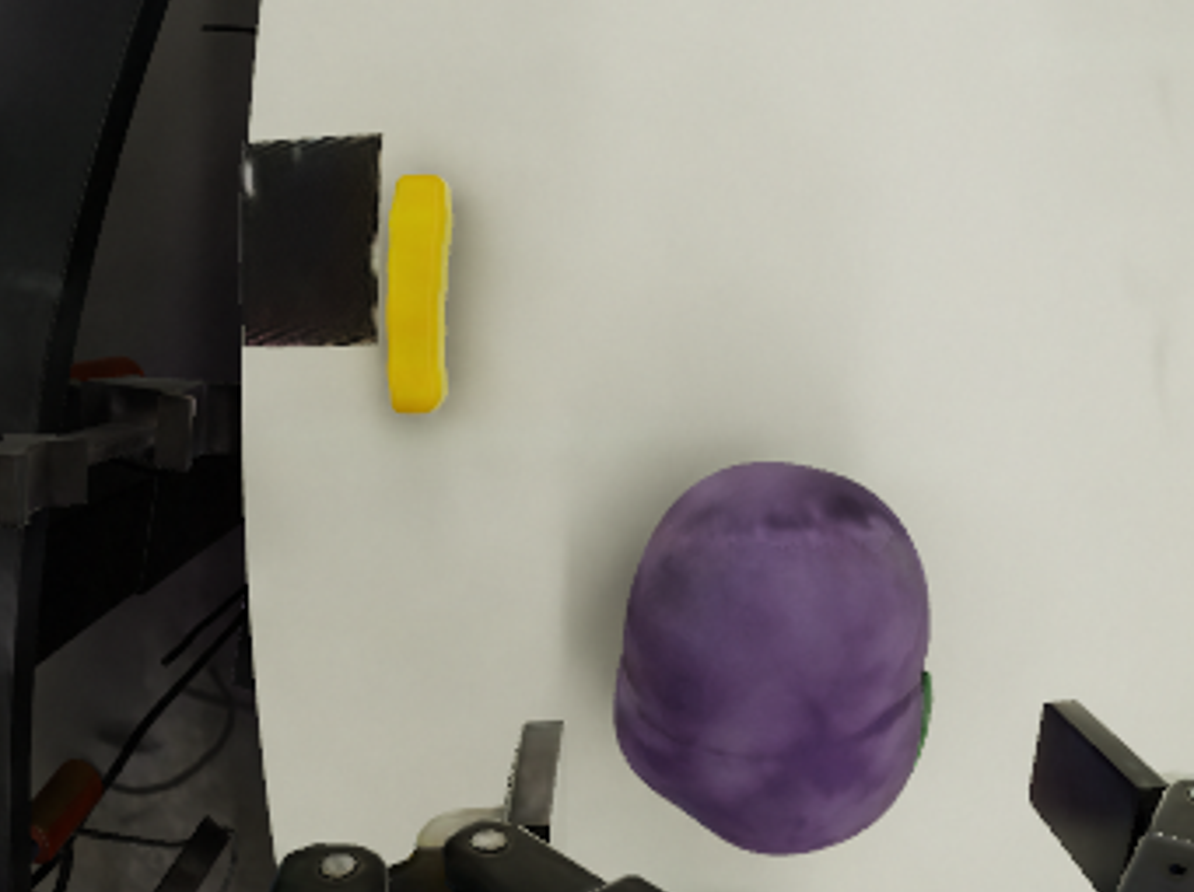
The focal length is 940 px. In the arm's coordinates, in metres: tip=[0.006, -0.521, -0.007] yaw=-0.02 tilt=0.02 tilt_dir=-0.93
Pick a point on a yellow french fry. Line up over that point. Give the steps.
Yellow french fry: pixel (425, 358)
Going straight down, the gripper lands at: (748, 625)
Gap right in the picture ≈ -0.074 m
Gap up in the picture ≈ 0.068 m
Picture right, in the arm's axes = (cos(yaw), sin(yaw)) = (cos(-0.02), sin(-0.02)) = (1.000, -0.020)
Picture up, in the arm's axes = (-sin(yaw), cos(yaw)) = (0.020, 1.000)
Move = gap right × picture right + gap up × picture up = -0.074 × (1.000, -0.020) + 0.068 × (0.020, 1.000) = (-0.073, 0.069) m
Target = tip + move = (0.006, -0.521) + (-0.073, 0.069) = (-0.067, -0.452) m
Distance to move = √((-0.073)² + 0.069²) = 0.100 m
Lined up before the move (within 0.02 m)? 0.100 ≥ 0.02, so no
